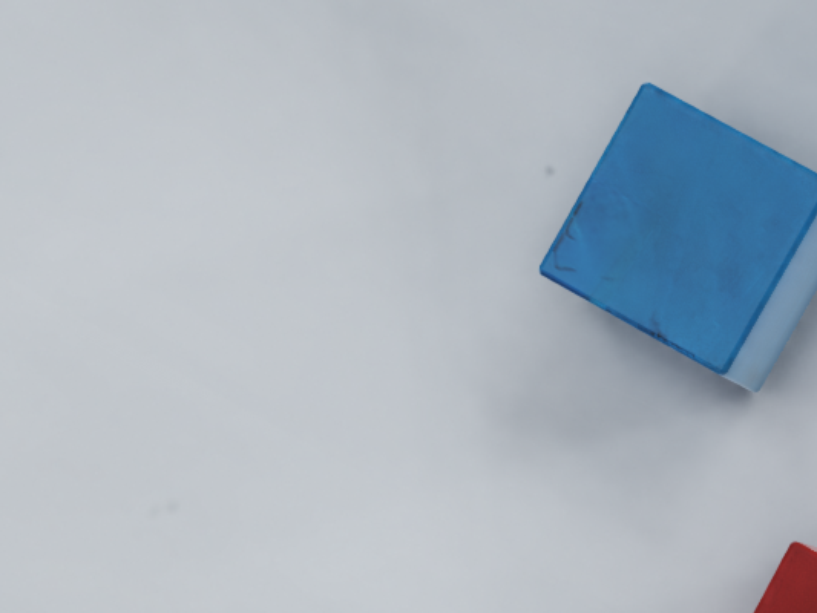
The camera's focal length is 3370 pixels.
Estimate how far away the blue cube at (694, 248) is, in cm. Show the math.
True size ≈ 4.9 cm
Opposite edges: (646, 334), (755, 140)
Size in the image = √((755 - 646)² + (334 - 140)²) = 223 px
Depth = focal length · true size / size in the image = 3370 · 4.9 / 223 = 74.0 cm
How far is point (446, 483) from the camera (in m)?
0.81
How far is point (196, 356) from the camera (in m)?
0.83
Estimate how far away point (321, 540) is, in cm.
81.6
